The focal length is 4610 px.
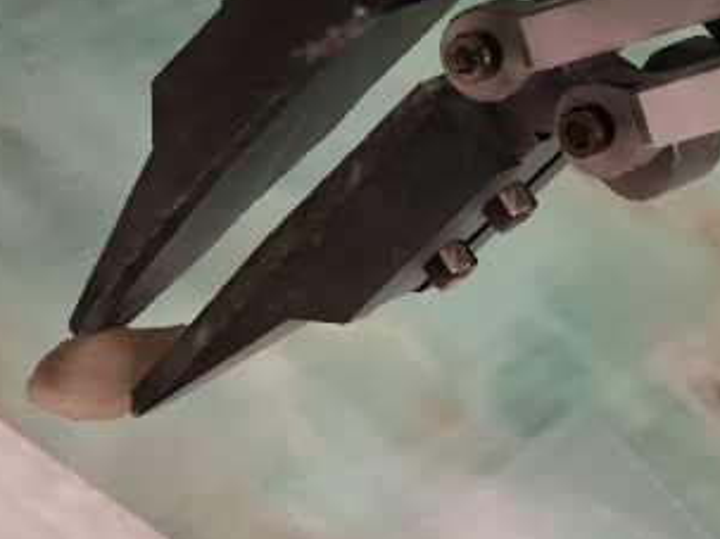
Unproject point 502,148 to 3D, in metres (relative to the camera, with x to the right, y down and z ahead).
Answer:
(0.014, -0.012, 0.461)

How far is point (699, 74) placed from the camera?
433mm

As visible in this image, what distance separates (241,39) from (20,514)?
73mm

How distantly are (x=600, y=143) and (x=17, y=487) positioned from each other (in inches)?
4.03

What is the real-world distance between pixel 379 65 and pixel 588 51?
0.047 metres

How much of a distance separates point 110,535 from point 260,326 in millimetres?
53

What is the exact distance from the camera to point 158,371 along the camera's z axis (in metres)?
0.491

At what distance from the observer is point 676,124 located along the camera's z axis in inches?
17.16

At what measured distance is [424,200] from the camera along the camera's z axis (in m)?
0.463

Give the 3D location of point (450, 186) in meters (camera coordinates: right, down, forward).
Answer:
(0.009, -0.008, 0.461)

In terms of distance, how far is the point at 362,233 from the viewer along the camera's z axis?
0.468m

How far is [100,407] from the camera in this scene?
1.613 ft

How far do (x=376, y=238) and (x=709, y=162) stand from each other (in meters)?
0.035

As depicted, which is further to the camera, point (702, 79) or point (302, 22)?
point (302, 22)

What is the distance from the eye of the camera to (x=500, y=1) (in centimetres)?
45.5

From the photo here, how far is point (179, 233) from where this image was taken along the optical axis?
1.591 feet

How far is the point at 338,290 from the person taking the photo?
0.471 metres

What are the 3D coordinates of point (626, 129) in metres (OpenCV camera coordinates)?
(0.026, -0.014, 0.447)
